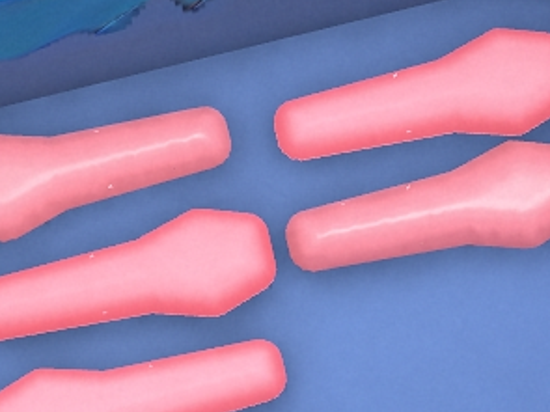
Operator: Would the surface at (452, 390) be more than 0.7 m from the camera in this shot? Answer yes or no.
Robot: yes
Operator: Depth to the surface at (163, 247), please. In metres, please. A rough figure will do.
Robot: around 1.2 m
Operator: what is distance of the surface at (530, 233) to the camera
In metres, please. A rough figure will do.
Robot: around 1.2 m
Operator: Checking: how far is the surface at (444, 68) from the surface at (163, 247), in metres? A rough figure will do.
Robot: around 0.1 m
Operator: How far from the camera would you say the surface at (375, 191) is, in metres? A rough figure will do.
Robot: around 1.2 m
Operator: The surface at (444, 68) — depth, in metres? A rough figure will do.
Robot: around 1.2 m
Operator: Range to the surface at (265, 146), in metres? A rough figure will do.
Robot: around 1.2 m
Operator: Give me the depth of the surface at (437, 366). In metres, please. A rough figure will do.
Robot: around 1.2 m
